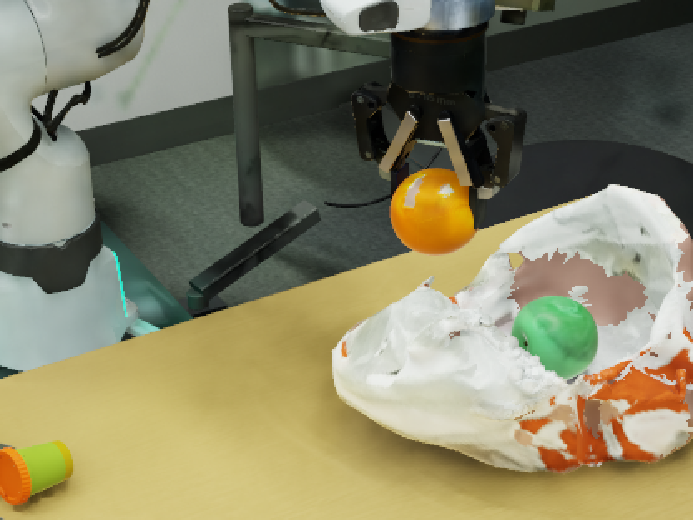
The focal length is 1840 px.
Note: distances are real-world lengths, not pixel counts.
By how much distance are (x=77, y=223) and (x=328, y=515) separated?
1.516 feet

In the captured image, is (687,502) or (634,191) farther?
(634,191)

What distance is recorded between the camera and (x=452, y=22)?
136.9cm

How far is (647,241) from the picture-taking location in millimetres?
1671

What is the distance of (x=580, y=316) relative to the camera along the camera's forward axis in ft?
5.406

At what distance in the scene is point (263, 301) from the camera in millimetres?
1833

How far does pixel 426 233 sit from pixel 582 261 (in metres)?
0.342

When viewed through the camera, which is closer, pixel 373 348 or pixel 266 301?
pixel 373 348

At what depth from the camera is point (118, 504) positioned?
1.539 meters

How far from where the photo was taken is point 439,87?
1.400 metres

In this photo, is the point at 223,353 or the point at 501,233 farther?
the point at 501,233

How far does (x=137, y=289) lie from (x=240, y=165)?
208 millimetres

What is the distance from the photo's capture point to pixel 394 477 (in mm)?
1564

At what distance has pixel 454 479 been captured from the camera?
5.119 ft

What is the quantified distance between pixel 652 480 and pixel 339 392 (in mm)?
273

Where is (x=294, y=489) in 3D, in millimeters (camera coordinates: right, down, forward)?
(-44, 194, 1553)

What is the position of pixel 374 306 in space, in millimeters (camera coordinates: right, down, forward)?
(28, 46, 1819)
